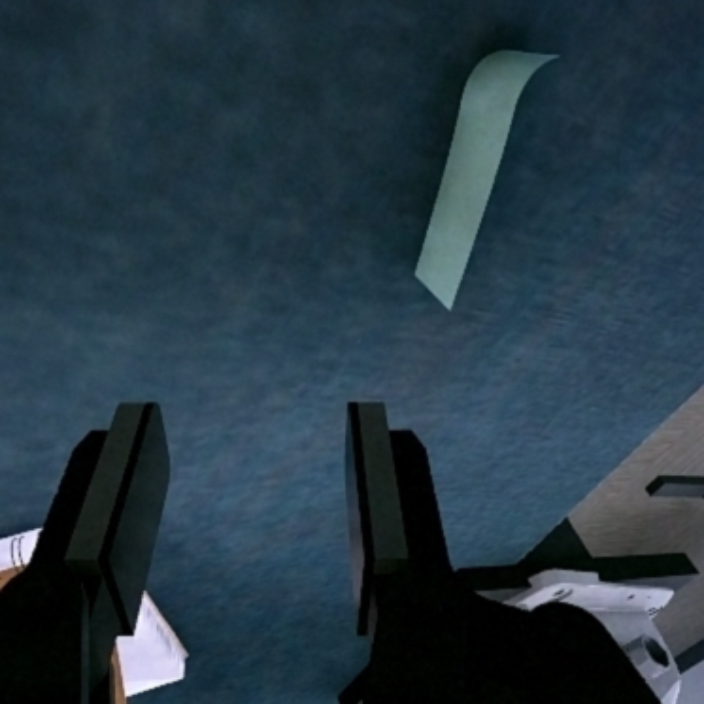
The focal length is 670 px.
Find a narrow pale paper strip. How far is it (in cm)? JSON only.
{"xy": [476, 176], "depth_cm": 17.1}
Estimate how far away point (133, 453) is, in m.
0.115
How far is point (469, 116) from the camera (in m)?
0.167
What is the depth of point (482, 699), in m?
0.093
